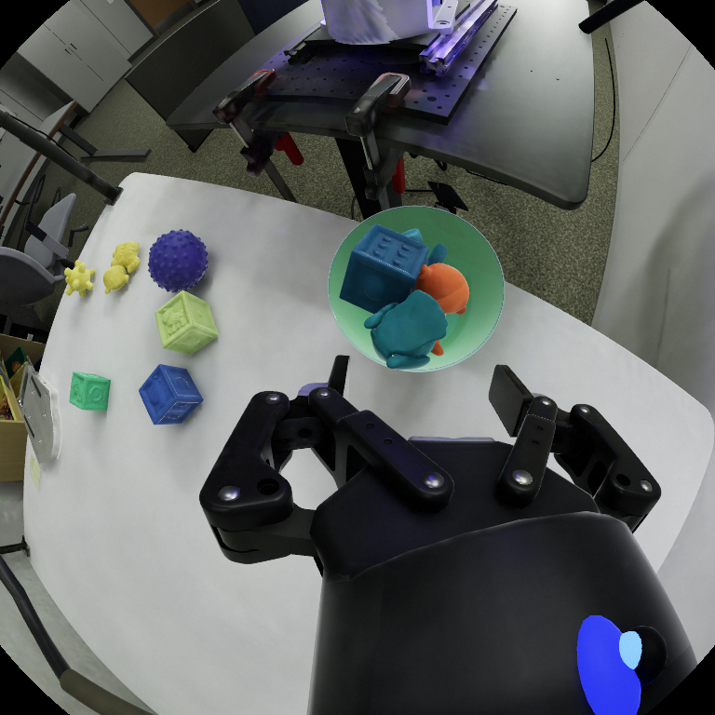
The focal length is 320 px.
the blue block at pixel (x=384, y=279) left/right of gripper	left
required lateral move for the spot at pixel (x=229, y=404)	left
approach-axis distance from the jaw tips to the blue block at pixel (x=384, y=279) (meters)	0.092
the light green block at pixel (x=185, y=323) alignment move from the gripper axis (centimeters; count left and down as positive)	[+24.3, +2.4]
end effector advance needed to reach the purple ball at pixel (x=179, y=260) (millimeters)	185
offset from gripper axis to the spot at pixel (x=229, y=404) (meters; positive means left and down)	[+0.197, +0.124]
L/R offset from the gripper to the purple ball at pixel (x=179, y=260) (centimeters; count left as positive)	+26.0
